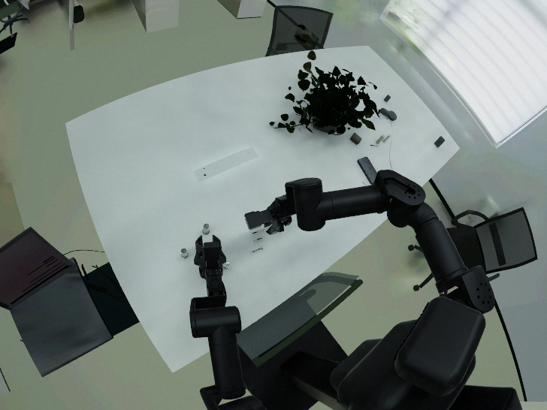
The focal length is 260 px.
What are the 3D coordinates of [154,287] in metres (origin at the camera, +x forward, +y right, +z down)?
(0.822, -0.413, 0.287)

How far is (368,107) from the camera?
40.56 inches

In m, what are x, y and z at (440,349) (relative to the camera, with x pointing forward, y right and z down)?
(0.282, 0.236, 0.204)

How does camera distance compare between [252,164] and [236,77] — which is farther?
[236,77]

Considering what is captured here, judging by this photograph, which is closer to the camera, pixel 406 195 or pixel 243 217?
pixel 406 195

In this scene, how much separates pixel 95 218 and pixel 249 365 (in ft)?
3.344

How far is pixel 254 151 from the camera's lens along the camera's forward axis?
114.7 cm

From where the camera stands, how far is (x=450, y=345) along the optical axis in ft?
0.920

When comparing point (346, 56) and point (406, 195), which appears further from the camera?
point (346, 56)

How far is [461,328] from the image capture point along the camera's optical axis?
0.967ft

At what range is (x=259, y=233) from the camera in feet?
3.304

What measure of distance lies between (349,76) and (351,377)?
1.181 metres

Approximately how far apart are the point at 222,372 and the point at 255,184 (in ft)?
2.405

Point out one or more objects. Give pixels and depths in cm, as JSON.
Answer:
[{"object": "chair", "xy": [469, 249], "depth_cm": 165.7}, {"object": "flat white strip", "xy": [205, 174], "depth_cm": 104.0}, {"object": "laptop", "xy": [44, 301], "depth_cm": 54.2}, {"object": "potted plant", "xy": [331, 107], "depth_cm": 123.7}, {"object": "phone", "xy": [370, 173], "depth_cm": 127.3}]

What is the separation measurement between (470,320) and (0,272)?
3.260 feet

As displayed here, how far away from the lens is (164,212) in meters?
0.938

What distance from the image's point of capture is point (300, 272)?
98.7cm

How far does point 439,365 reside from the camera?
10.40 inches
